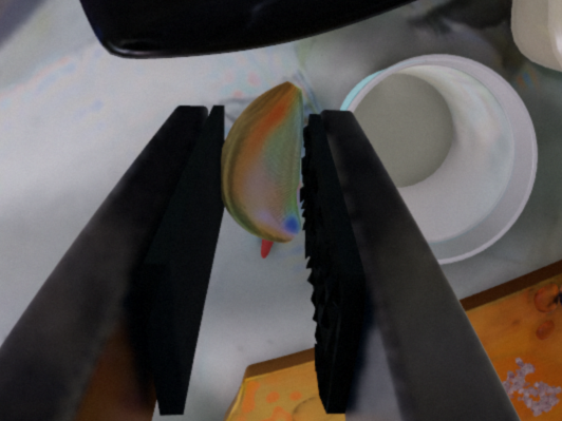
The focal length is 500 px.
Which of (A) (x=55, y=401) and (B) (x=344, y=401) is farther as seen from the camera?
(B) (x=344, y=401)

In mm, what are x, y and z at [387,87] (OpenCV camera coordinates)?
(49, -56, 222)

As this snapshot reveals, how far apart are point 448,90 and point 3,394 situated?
0.208 meters

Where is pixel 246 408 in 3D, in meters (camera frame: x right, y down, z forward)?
(-0.019, 0.110, 0.264)

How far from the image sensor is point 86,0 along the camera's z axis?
6.37 inches

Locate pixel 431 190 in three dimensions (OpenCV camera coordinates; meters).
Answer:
(0.067, -0.008, 0.218)

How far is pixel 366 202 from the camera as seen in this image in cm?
5.5

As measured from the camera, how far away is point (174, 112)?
0.085 m

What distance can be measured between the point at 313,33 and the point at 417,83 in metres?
0.079

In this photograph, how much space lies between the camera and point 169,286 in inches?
1.74

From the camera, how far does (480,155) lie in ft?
0.630

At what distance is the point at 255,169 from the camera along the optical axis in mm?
84

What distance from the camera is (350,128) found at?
0.080 metres

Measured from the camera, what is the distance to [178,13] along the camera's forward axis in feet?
0.612

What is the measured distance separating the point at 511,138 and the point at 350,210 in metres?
0.131

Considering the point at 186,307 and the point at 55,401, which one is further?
the point at 186,307

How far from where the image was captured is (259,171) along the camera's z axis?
8.5 centimetres

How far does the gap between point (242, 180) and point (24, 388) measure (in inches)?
2.37

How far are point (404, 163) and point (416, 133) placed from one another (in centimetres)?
1.5

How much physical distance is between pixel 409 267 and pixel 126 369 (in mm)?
26
